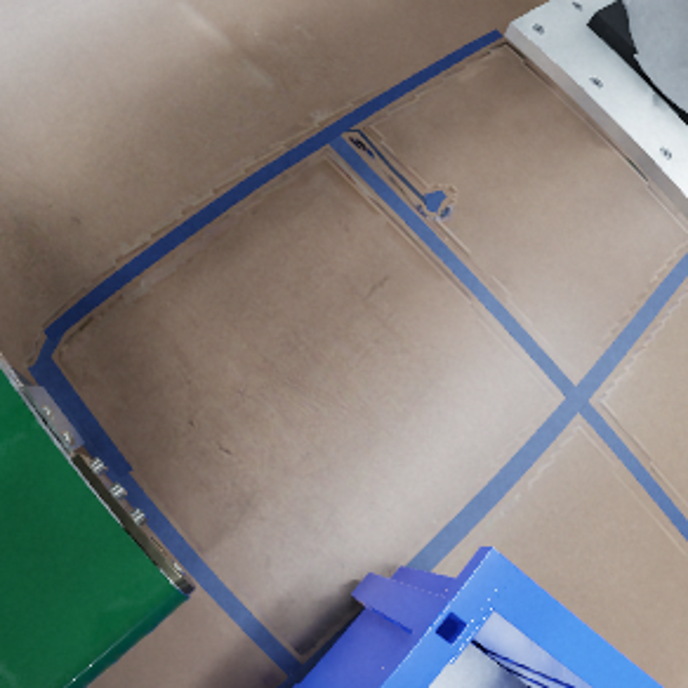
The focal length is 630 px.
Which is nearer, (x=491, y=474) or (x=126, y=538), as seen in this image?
(x=126, y=538)

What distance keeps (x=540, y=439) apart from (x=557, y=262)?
0.12 meters

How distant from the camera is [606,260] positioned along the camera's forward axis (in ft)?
1.39

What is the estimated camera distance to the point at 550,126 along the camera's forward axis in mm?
449

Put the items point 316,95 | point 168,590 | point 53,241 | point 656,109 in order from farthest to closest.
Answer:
point 656,109 > point 316,95 > point 53,241 > point 168,590

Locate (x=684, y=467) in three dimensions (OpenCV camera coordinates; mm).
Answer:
(234, 86, 388)

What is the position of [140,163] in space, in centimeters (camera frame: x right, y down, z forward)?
(-13.2, -11.6, 38.4)

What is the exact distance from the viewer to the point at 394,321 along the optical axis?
38.2 cm

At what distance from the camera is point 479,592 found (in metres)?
0.21

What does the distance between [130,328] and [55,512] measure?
0.426 feet

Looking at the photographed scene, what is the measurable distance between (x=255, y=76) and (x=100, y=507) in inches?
12.12

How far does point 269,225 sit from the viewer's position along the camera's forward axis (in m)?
0.39

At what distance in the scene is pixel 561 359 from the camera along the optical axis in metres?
0.39

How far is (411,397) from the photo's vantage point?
37.1cm

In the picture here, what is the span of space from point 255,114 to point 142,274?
0.14 m

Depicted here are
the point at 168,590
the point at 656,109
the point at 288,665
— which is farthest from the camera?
the point at 656,109

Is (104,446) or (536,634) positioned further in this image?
(104,446)

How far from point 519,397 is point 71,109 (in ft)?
1.16

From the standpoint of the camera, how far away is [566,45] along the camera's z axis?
45.8 centimetres

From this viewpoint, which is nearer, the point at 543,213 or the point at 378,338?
the point at 378,338

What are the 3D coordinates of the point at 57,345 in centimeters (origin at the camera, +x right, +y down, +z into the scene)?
(-16.7, 0.1, 34.3)

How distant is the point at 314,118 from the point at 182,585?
0.31 m

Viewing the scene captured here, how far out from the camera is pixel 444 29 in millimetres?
460
